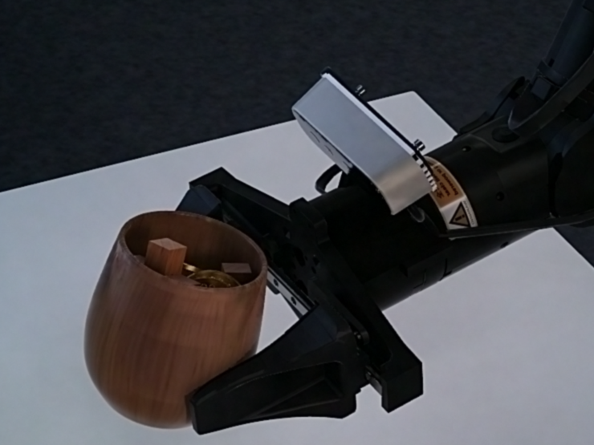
Give the depth of the reddish-brown wooden block at (160, 251) relative to the camera. 896mm
Can you tell me which is farther away, the spot at pixel (33, 89) or the spot at pixel (495, 119)? the spot at pixel (33, 89)
How much distance lies between the spot at pixel (94, 357) and the reddish-brown wooden block at (160, 251), point to point? 58mm
